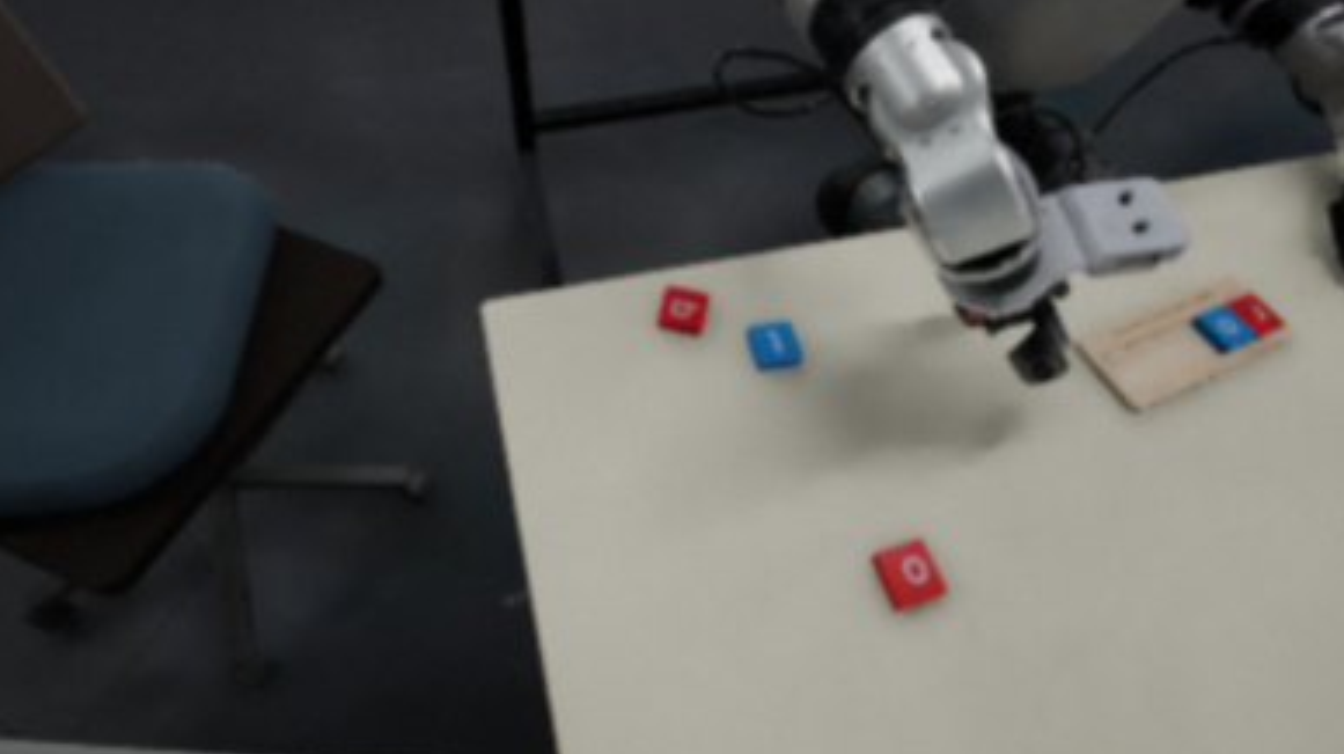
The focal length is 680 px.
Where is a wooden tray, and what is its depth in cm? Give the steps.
Pixel: (1133, 359)
Edges: (1165, 302), (1202, 381)
Size in the image = √((1202 - 1165)² + (381 - 302)²) = 87 px
True size ≈ 6.7 cm
Depth = focal length × true size / size in the image = 680 × 6.7 / 87 = 52.4 cm
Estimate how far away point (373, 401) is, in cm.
125.3
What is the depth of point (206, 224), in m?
0.795
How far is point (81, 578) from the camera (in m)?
0.630
